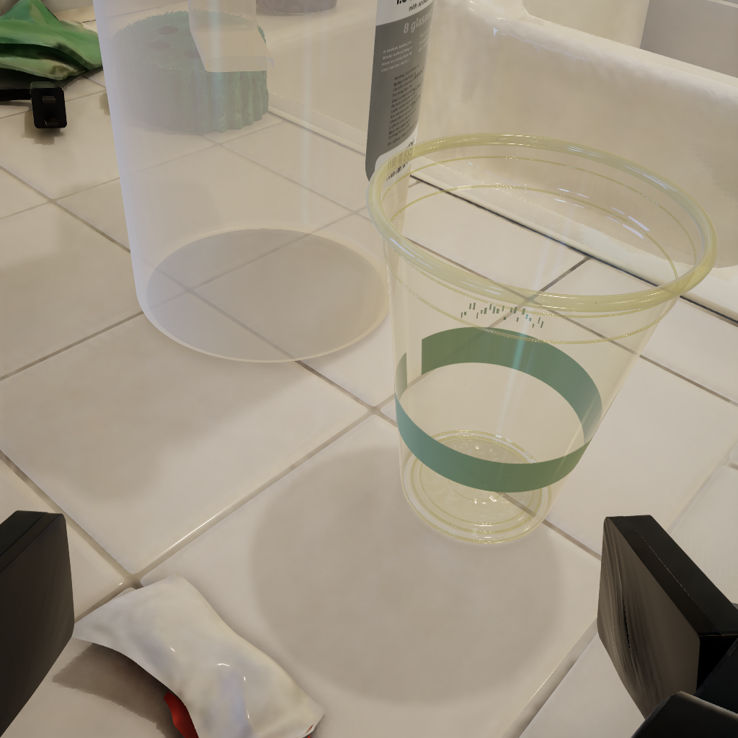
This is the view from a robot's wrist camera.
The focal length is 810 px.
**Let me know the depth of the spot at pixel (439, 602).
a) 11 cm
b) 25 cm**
b) 25 cm

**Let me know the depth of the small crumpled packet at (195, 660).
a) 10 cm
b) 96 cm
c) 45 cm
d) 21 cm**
d) 21 cm

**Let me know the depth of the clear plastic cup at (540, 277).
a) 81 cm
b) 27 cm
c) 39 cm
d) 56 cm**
b) 27 cm

